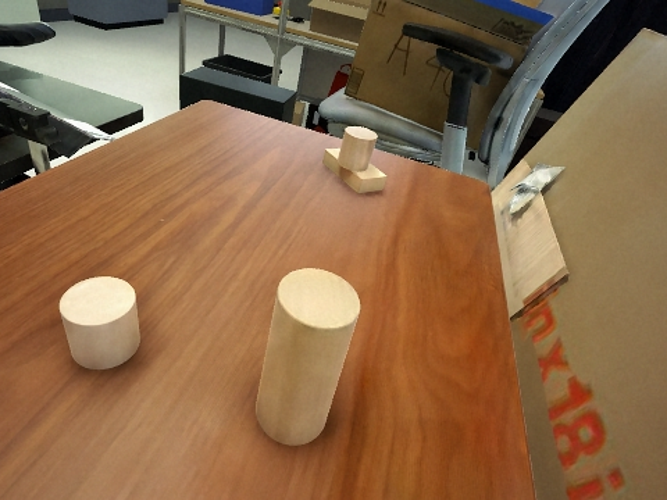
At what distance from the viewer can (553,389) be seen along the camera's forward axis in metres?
0.229

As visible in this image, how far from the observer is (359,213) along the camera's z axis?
32.6 centimetres

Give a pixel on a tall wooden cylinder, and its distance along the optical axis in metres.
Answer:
[313, 320], 0.137 metres

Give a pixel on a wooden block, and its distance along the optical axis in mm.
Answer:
(363, 178), 345 mm

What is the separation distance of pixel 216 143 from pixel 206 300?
209 mm

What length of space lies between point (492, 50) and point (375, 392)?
0.951 metres

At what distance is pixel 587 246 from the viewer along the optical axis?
27.0 cm

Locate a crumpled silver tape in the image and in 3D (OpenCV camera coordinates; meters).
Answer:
[524,193], at (0.180, -0.054, 0.398)

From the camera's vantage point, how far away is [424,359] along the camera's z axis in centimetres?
21.7

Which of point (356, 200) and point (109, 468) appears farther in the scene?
point (356, 200)

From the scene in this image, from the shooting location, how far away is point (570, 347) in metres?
0.234

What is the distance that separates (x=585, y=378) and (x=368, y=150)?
0.221m

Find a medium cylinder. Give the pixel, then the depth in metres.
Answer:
(350, 153), 0.343 metres

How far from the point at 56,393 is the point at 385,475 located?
0.138 m

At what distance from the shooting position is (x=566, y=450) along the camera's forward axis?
0.201 metres

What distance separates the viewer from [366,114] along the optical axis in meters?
1.119

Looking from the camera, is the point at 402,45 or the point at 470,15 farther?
the point at 402,45

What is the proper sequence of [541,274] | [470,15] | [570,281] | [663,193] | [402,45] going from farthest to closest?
[402,45]
[470,15]
[541,274]
[570,281]
[663,193]

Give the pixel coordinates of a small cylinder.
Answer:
(96, 340)

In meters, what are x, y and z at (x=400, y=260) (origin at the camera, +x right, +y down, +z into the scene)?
(0.046, 0.007, 0.286)

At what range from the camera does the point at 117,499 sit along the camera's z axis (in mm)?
131

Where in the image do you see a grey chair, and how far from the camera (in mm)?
(403, 136), 1119 mm

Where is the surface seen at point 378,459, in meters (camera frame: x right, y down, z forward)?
(0.018, 0.086, 0.167)
